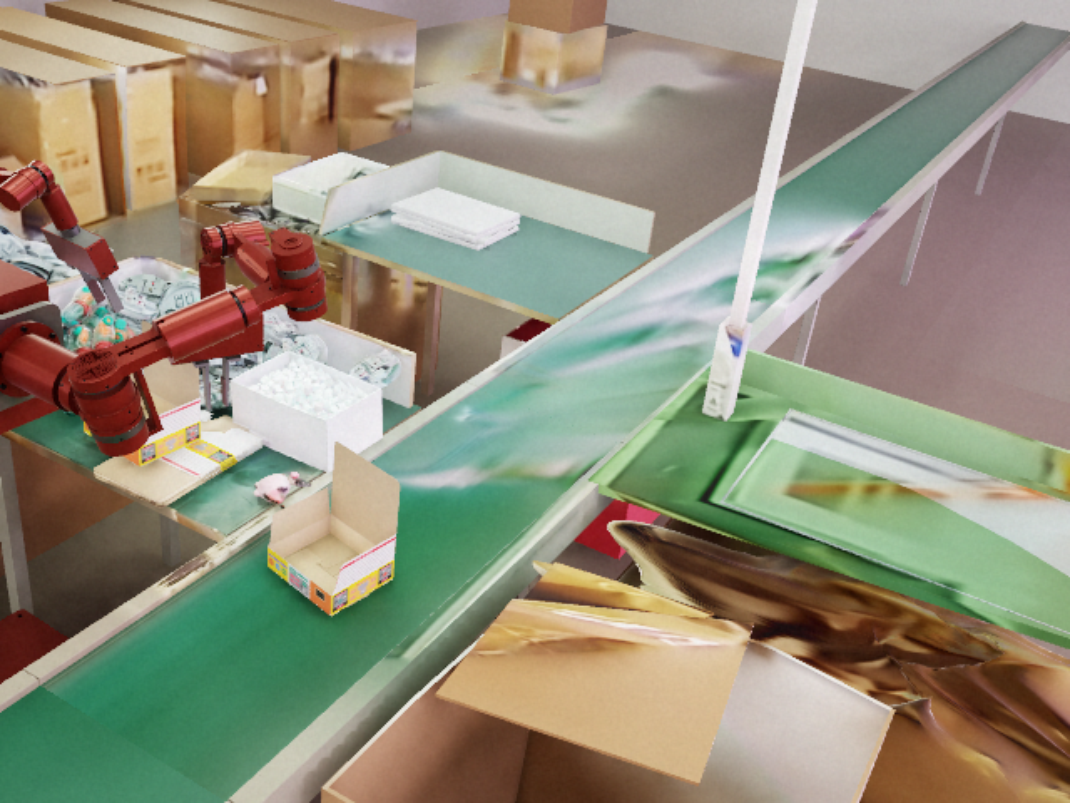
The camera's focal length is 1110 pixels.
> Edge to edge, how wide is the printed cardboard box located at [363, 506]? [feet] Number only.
0.8
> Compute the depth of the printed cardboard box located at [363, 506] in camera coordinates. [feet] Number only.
6.3
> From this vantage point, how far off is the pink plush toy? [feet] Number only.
6.8
